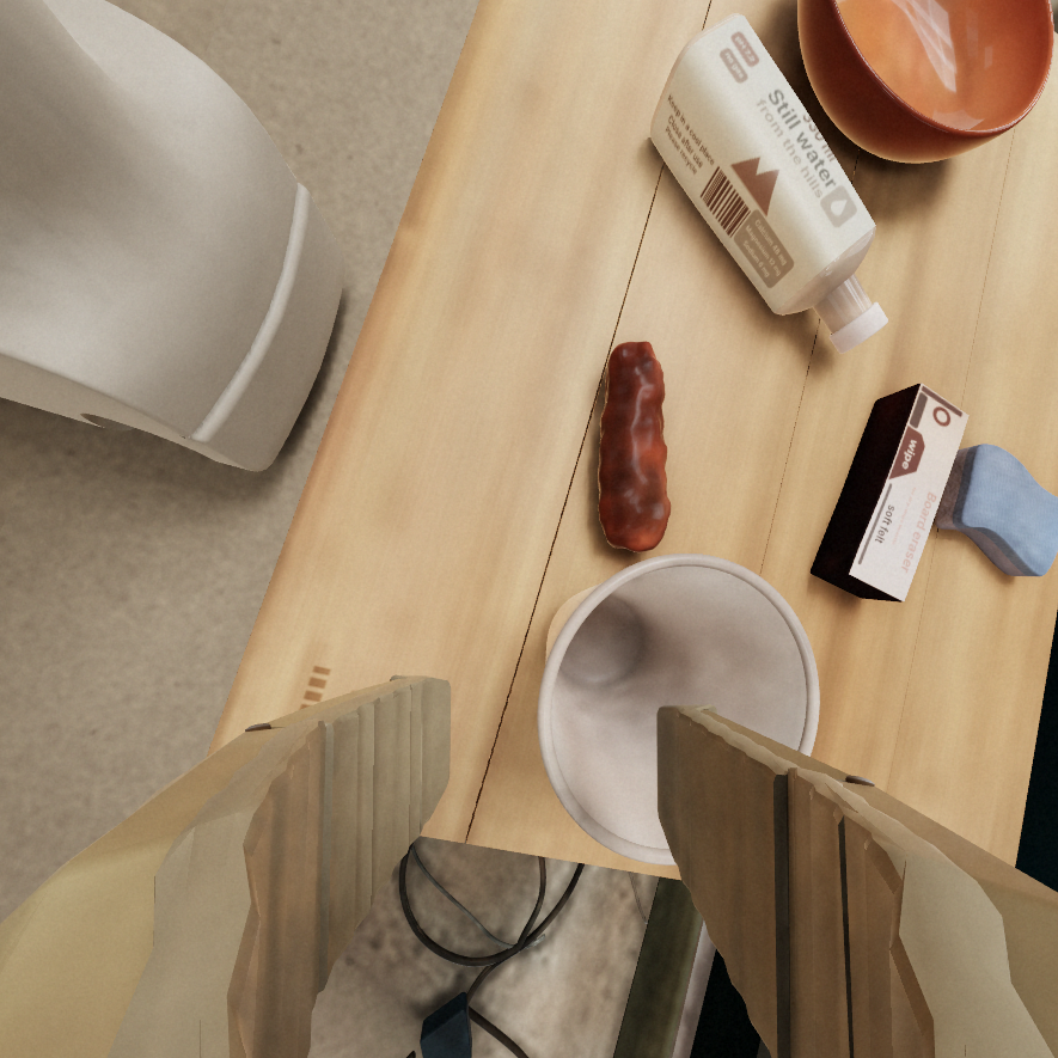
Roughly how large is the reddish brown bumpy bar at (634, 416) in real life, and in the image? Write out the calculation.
Actual span: about 13.1 cm
Endpoints: (634, 341), (634, 552)
Span in pixels = 552 - 341 = 211 px
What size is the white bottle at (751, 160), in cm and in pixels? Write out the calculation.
Actual span: about 19.2 cm
Endpoints: (680, 51), (855, 318)
Span in pixels = sqrt((855 - 680)^2 + (318 - 51)^2) = 319 px
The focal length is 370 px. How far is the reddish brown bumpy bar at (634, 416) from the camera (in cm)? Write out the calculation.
Depth = focal length * actual span / span in pixels = 370 * 13.1 / 211 = 23.0 cm
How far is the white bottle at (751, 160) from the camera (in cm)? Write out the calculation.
Depth = focal length * actual span / span in pixels = 370 * 19.2 / 319 = 22.3 cm
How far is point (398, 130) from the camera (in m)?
0.666
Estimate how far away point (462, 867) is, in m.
0.652
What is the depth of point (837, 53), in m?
0.241
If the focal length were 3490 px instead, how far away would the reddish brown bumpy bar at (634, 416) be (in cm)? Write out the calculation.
Depth = focal length * actual span / span in pixels = 3490 * 13.1 / 211 = 216.7 cm
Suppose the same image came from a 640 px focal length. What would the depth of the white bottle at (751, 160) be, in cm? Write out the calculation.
Depth = focal length * actual span / span in pixels = 640 * 19.2 / 319 = 38.5 cm
